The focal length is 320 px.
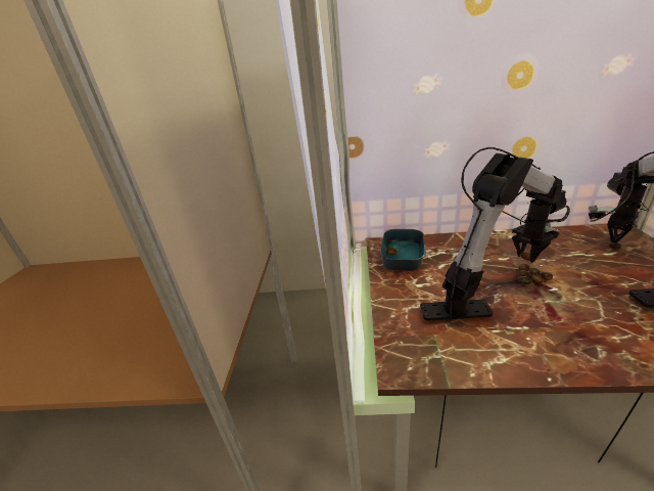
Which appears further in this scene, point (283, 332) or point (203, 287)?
point (283, 332)

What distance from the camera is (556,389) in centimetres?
75.3

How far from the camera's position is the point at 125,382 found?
2.907 feet

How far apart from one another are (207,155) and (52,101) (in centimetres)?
83.0

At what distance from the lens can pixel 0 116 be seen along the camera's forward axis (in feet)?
4.004

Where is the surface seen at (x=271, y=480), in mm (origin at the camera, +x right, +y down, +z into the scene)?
(-226, 953, 1309)

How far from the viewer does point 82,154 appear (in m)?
1.287

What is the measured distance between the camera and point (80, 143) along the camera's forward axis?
4.149 ft

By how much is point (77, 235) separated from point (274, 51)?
51.11 inches

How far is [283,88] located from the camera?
1.729 m

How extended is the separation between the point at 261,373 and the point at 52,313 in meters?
0.984

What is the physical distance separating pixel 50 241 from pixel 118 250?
0.306 m

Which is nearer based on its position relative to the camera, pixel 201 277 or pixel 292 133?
pixel 201 277

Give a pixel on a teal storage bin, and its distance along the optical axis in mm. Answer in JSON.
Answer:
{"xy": [413, 238], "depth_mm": 1377}

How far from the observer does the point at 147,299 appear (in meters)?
1.215

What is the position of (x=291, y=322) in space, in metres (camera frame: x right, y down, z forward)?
(-0.230, 0.503, 2.101)

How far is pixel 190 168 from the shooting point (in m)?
0.751

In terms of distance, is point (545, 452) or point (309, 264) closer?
point (545, 452)
